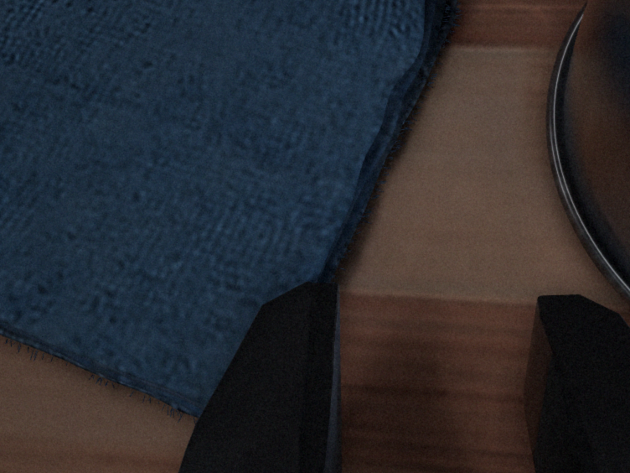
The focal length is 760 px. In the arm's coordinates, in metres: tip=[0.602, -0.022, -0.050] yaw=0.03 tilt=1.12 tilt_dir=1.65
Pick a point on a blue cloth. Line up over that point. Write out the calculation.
Blue cloth: pixel (193, 184)
Spot straight below the gripper: (442, 383)
Gap right in the picture ~ -0.047 m
Gap up in the picture ~ 0.038 m
Picture right, in the arm's axes = (cos(yaw), sin(yaw)) = (cos(0.03), sin(0.03)) = (1.000, 0.030)
Picture up, in the arm's axes = (-sin(yaw), cos(yaw)) = (-0.030, 1.000)
Move = gap right * picture right + gap up * picture up = -0.047 * (1.000, 0.030) + 0.038 * (-0.030, 1.000) = (-0.048, 0.037) m
New position = tip + move = (0.602, -0.022) + (-0.048, 0.037) = (0.554, 0.015) m
Length of the move = sqrt((-0.048)**2 + 0.037**2) = 0.061 m
Lined up to begin with (within 0.02 m)? 0.061 >= 0.02, so no
